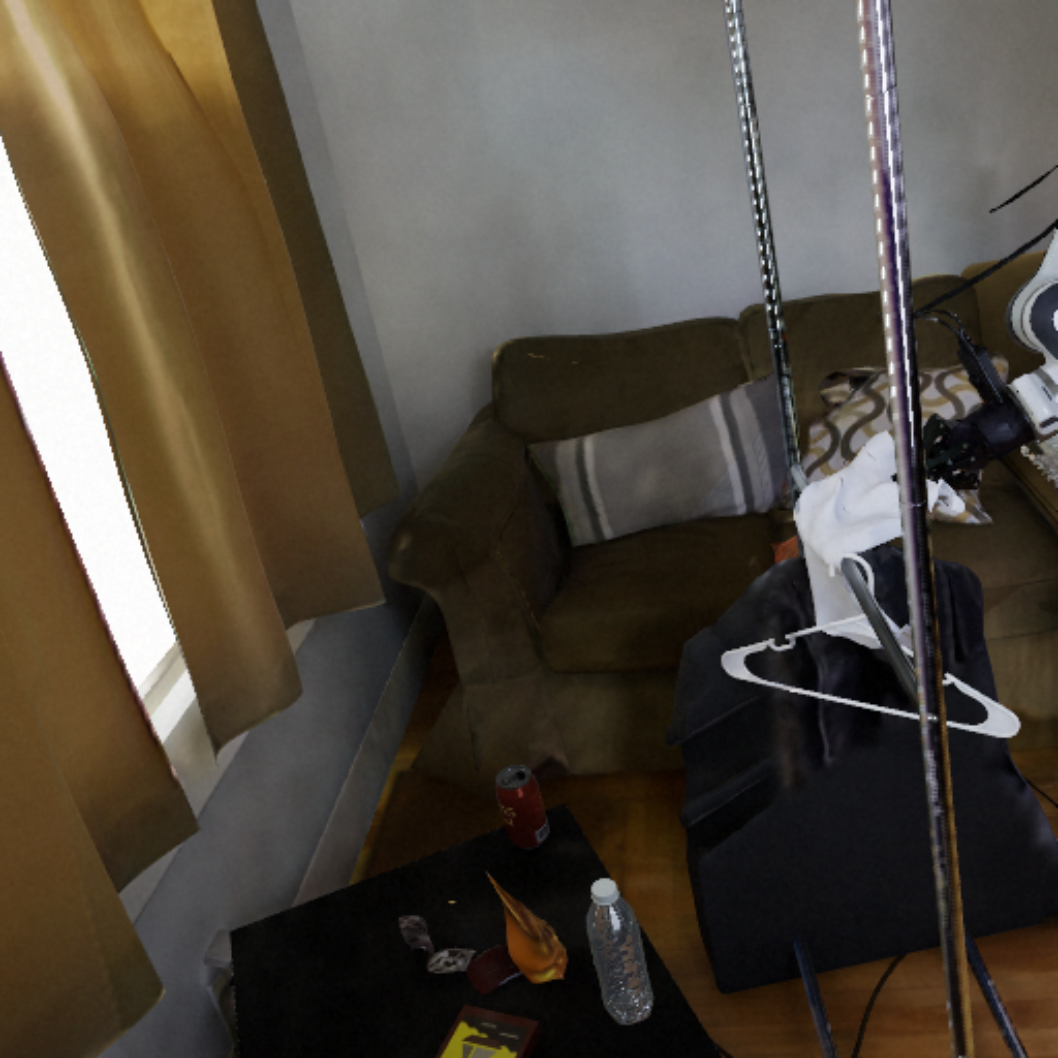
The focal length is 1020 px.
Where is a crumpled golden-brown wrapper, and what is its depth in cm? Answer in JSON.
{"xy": [534, 951], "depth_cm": 128.6}
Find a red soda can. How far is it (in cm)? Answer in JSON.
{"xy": [513, 796], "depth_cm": 153.0}
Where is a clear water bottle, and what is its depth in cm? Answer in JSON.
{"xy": [610, 924], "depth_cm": 118.5}
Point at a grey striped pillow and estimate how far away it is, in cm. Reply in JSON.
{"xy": [672, 472], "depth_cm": 248.8}
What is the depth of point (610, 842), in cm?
217.7
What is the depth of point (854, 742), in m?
1.592
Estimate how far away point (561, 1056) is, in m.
1.226
